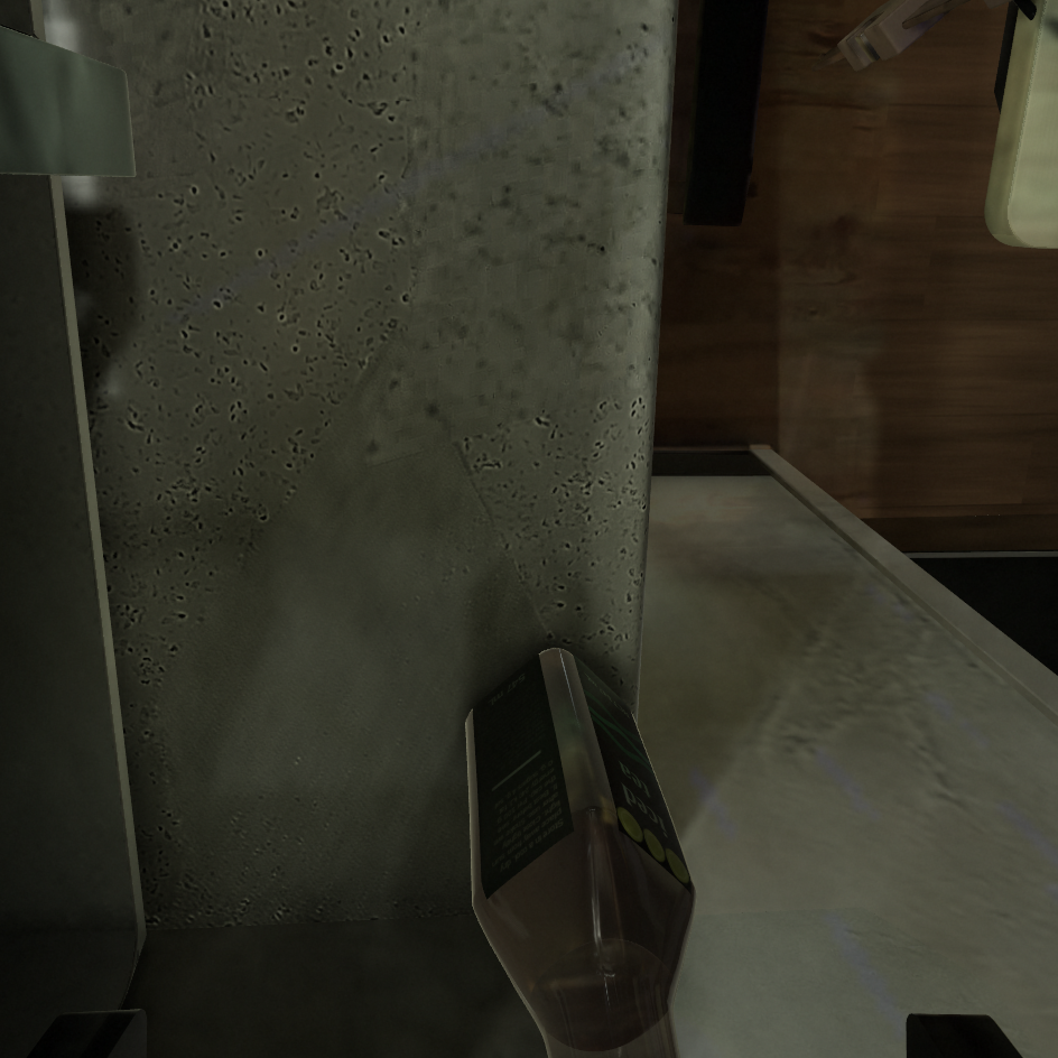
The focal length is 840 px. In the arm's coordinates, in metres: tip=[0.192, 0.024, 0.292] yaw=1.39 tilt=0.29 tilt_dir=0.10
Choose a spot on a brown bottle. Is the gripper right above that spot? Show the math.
Brown bottle: at (567, 794)
Spot straight below the gripper: (466, 388)
Error right in the picture ≈ 0.033 m
Error up in the picture ≈ -0.125 m
Picture right, in the arm's axes = (cos(yaw), sin(yaw)) = (cos(1.39), sin(1.39)) = (0.180, 0.984)
Picture up, in the arm's axes = (-sin(yaw), cos(yaw)) = (-0.984, 0.180)
Move = error right × picture right + error up × picture up = 0.033 × (0.180, 0.984) + (-0.125) × (-0.984, 0.180) = (0.129, 0.010) m
New position = tip + move = (0.192, 0.024) + (0.129, 0.010) = (0.321, 0.034) m
Length of the move = √(0.129² + 0.010²) = 0.129 m
Lined up (within 0.02 m)? 0.129 ≥ 0.02, so no
